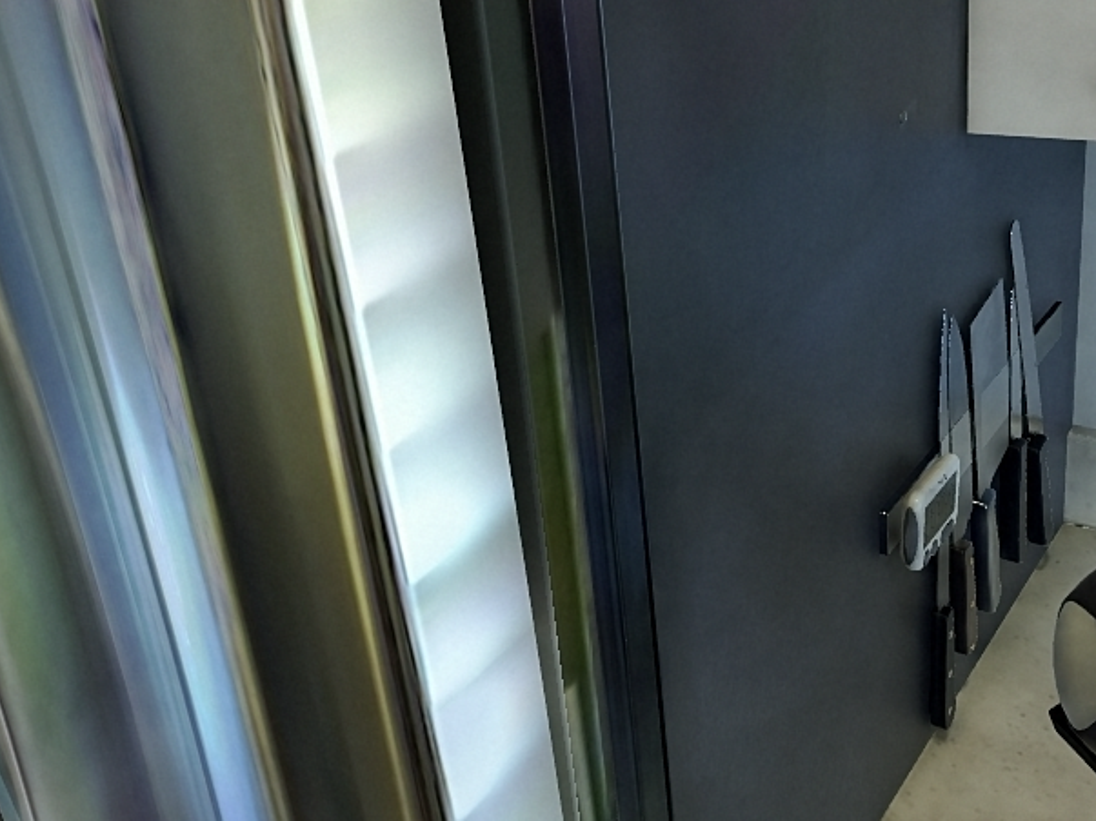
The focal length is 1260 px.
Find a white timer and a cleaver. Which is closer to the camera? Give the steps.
White timer: pixel (933, 525), depth ≈ 88.3 cm
Cleaver: pixel (993, 360), depth ≈ 100.5 cm
Compare the depths: 88.3 < 100.5
Answer: white timer
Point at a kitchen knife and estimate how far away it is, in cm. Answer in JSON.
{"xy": [944, 674], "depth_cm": 99.7}
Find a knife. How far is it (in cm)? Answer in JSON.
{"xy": [1036, 498], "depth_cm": 115.3}
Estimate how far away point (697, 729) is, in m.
0.693
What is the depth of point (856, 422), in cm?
81.5
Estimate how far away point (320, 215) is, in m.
0.465
